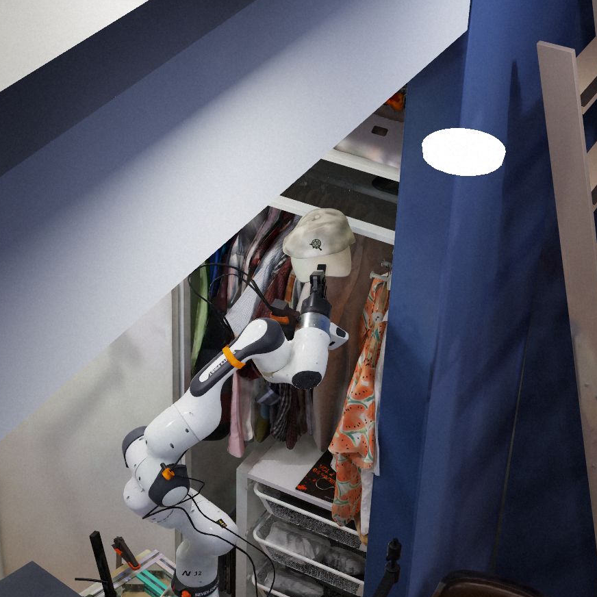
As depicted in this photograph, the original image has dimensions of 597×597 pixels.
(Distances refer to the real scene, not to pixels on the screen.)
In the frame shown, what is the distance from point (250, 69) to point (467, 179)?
1263 millimetres

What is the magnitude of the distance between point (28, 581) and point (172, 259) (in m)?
1.905

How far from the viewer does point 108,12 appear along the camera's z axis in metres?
3.976

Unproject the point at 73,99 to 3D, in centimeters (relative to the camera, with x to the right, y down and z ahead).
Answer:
(-30.6, -27.0, 210.5)

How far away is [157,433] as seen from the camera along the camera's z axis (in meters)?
3.670

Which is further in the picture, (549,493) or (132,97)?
(549,493)

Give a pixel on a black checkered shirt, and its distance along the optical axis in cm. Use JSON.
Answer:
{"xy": [282, 420], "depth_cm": 463.1}

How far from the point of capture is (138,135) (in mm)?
2288

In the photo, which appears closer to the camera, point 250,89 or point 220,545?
point 250,89

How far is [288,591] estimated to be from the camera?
16.353 feet

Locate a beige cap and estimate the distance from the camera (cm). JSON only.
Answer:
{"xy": [308, 250], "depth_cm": 391.8}

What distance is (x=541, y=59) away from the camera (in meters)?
3.644

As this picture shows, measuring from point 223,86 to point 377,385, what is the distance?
1747 mm

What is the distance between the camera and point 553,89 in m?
3.666

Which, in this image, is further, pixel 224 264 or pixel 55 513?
pixel 55 513

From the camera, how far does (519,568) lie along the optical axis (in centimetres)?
518.9

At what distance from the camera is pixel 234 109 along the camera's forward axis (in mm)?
2535

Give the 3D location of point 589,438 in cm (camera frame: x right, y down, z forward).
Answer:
(77.5, 37.2, 412.5)

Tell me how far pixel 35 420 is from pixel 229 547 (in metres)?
1.206
